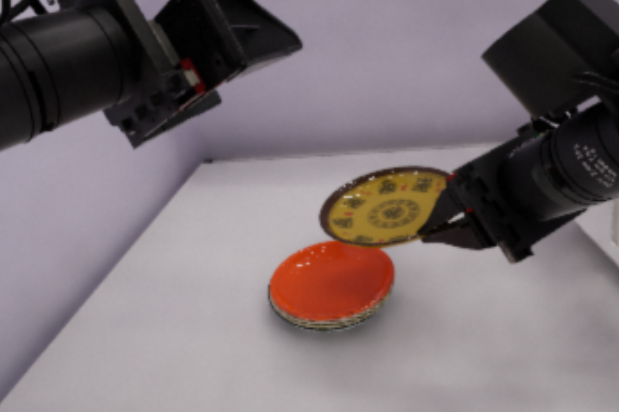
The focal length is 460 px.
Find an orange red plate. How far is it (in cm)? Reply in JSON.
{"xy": [321, 279], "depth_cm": 57.7}
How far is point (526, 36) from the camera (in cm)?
27.4
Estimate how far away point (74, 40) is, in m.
0.23
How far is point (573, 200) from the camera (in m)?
0.30
